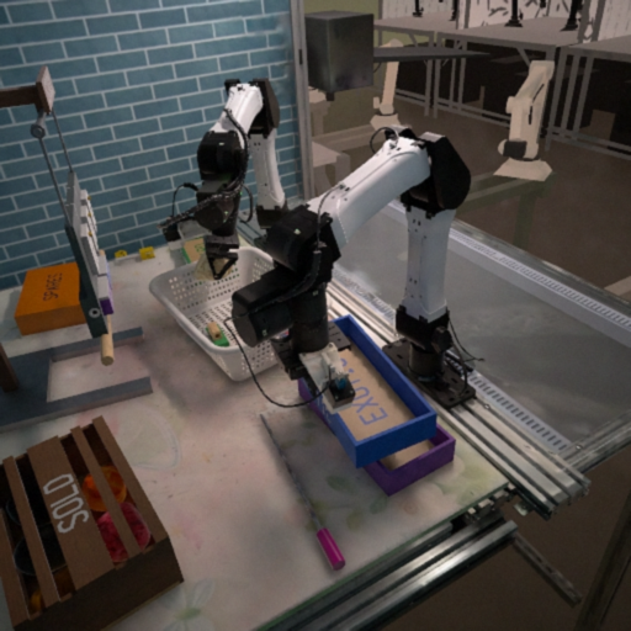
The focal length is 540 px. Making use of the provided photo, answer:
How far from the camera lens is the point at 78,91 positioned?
4.348 feet

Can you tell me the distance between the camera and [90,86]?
1.334 metres

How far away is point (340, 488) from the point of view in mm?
816

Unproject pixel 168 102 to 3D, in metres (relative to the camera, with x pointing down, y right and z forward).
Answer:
(-0.564, -0.391, 1.443)

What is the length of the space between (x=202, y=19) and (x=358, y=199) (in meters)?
0.996

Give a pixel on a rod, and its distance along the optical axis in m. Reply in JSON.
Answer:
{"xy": [334, 552], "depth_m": 0.708}

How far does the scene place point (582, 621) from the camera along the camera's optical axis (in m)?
1.243

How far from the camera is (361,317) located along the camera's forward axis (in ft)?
3.908

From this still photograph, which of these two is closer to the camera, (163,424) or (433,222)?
(433,222)

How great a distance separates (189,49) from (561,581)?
1.614m

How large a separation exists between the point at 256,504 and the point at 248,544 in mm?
64

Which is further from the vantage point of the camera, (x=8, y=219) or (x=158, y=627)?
(x=8, y=219)

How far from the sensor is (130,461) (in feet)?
2.898

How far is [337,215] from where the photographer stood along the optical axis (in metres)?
0.667

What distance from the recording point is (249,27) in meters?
1.463

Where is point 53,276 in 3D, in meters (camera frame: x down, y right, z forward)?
(-0.094, -0.634, 1.317)

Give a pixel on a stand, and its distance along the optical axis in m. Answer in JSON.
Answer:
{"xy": [16, 380], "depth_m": 1.030}

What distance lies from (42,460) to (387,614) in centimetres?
51.4
